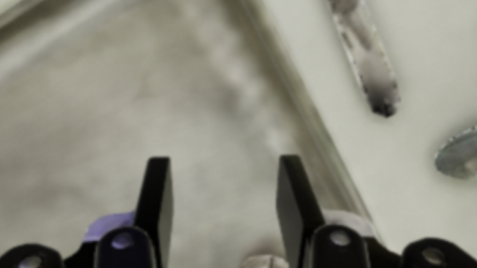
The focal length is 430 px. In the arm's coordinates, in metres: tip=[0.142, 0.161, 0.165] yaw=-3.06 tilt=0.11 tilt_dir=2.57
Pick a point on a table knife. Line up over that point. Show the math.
Table knife: at (350, 3)
Going straight down, the gripper lands at: (200, 17)
Gap right in the image ≈ 0.055 m
Gap up in the image ≈ 0.042 m
Image right, in the arm's axes = (cos(yaw), sin(yaw)) = (cos(-3.06), sin(-3.06)) = (-0.997, -0.082)
Image up, in the arm's axes = (-sin(yaw), cos(yaw)) = (0.082, -0.997)
Move = gap right × image right + gap up × image up = 0.055 × (-0.997, -0.082) + 0.042 × (0.082, -0.997) = (-0.051, -0.046) m
New position = tip + move = (0.142, 0.161) + (-0.051, -0.046) = (0.091, 0.115) m
Length of the move = √((-0.051)² + (-0.046)²) = 0.069 m
Lined up already (within 0.02 m)? 0.069 ≥ 0.02, so no
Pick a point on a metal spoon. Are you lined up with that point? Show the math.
Metal spoon: at (262, 264)
Going straight down, the gripper lands at: (200, 17)
Gap right in the image ≈ 0.059 m
Gap up in the image ≈ -0.259 m
Image right, in the arm's axes = (cos(yaw), sin(yaw)) = (cos(-3.06), sin(-3.06)) = (-0.997, -0.082)
Image up, in the arm's axes = (-sin(yaw), cos(yaw)) = (0.082, -0.997)
Move = gap right × image right + gap up × image up = 0.059 × (-0.997, -0.082) + (-0.259) × (0.082, -0.997) = (-0.080, 0.253) m
New position = tip + move = (0.142, 0.161) + (-0.080, 0.253) = (0.062, 0.414) m
Length of the move = √((-0.080)² + 0.253²) = 0.265 m
Lined up (within 0.02 m)? 0.265 ≥ 0.02, so no
